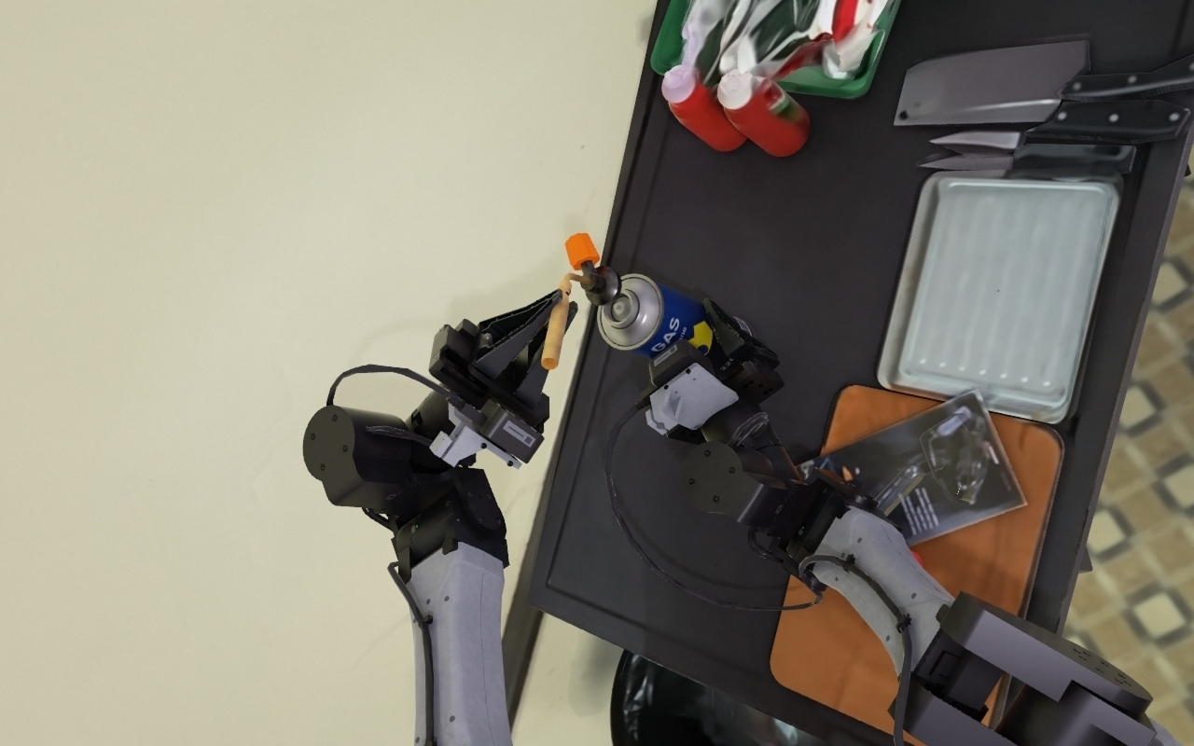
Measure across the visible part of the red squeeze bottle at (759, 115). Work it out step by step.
Actual span ≈ 5.4 cm
Edge pixels: (744, 134), (781, 88)
Span in the image = sqrt((781 - 744)^2 + (134 - 88)^2) = 59 px
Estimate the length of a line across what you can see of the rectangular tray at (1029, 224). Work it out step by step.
Actual span ≈ 16.7 cm
Edge pixels: (903, 258), (1099, 299)
Span in the image = sqrt((1099 - 903)^2 + (299 - 258)^2) = 200 px
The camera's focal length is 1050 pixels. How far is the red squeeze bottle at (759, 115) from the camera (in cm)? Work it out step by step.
Depth = focal length * actual span / span in the image = 1050 * 5.4 / 59 = 96.1 cm
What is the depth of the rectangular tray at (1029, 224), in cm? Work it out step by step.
Depth = focal length * actual span / span in the image = 1050 * 16.7 / 200 = 87.7 cm
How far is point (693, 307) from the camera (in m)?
0.94
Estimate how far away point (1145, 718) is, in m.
0.62
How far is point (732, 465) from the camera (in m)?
0.82
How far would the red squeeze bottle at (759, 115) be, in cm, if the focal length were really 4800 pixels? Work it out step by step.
Depth = focal length * actual span / span in the image = 4800 * 5.4 / 59 = 439.3 cm
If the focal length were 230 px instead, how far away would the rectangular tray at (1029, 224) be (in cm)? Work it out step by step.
Depth = focal length * actual span / span in the image = 230 * 16.7 / 200 = 19.2 cm
